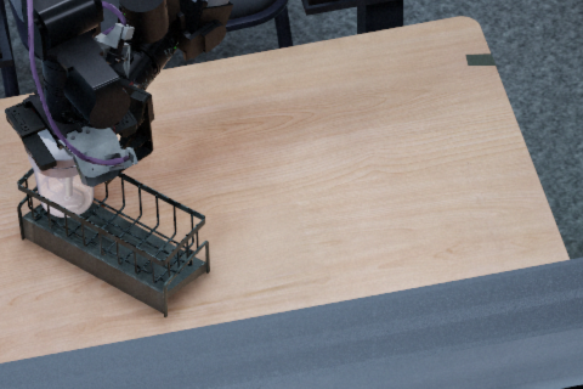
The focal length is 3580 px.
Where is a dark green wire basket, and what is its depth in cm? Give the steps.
Pixel: (157, 272)
Opposite edges: (88, 272), (138, 181)
Size in the image = sqrt((138 - 88)^2 + (272 - 181)^2) = 104 px
Real size ≈ 13.2 cm
Depth = focal length * real size / size in the image = 3580 * 13.2 / 104 = 454.4 cm
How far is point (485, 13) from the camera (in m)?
5.612
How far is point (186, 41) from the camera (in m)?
4.492
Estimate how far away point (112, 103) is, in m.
4.172
